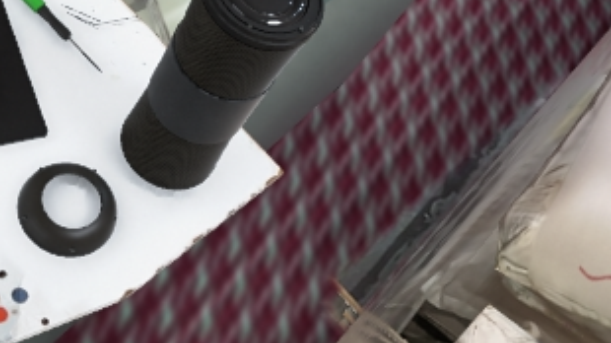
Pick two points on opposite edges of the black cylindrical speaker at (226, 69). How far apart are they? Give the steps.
Actual size ≈ 8.0 cm
Edges: (169, 40), (267, 91)
Size in pixels = √((267 - 169)² + (91 - 40)²) = 110 px
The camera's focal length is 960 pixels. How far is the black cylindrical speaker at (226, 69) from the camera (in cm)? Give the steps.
Distance = focal length × actual size / size in pixels = 960 × 8.0 / 110 = 69.8 cm
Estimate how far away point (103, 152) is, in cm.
82.5
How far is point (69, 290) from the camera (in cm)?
75.4
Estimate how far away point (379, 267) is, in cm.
218.6
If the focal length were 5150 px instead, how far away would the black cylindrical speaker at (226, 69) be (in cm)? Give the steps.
Distance = focal length × actual size / size in pixels = 5150 × 8.0 / 110 = 374.5 cm
